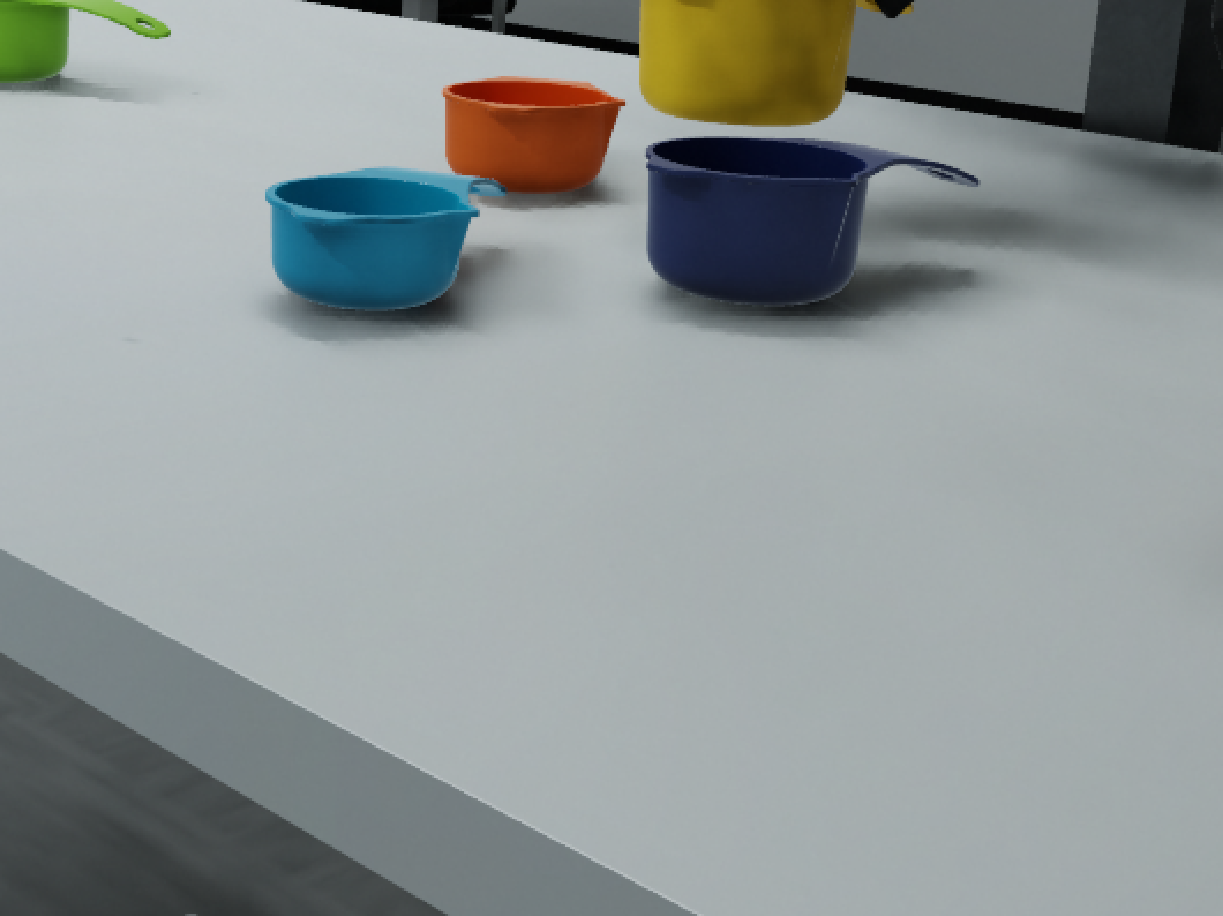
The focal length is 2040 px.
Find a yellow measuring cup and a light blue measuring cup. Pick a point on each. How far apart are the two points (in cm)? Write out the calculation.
Yellow measuring cup: at (774, 54), depth ≈ 74.0 cm
Light blue measuring cup: at (349, 252), depth ≈ 62.6 cm
Offset in the image plane ≈ 17.0 cm
Depth offset = 74.0 - 62.6 = 11.4 cm
Total distance = √(offset in the image plane² + depth offset²) = √(17.0² + 11.4²) = 20.5 cm
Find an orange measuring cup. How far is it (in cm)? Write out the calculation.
Pixel: (554, 125)
Edges: (445, 134), (611, 134)
Apparent size = 611 - 445 = 166 px
True size ≈ 6.8 cm
Depth = focal length × true size / apparent size = 2040 × 6.8 / 166 = 83.6 cm
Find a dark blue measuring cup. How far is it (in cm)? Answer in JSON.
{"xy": [725, 197], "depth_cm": 65.2}
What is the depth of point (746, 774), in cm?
35.5
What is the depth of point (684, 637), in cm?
41.0
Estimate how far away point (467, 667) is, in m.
0.392
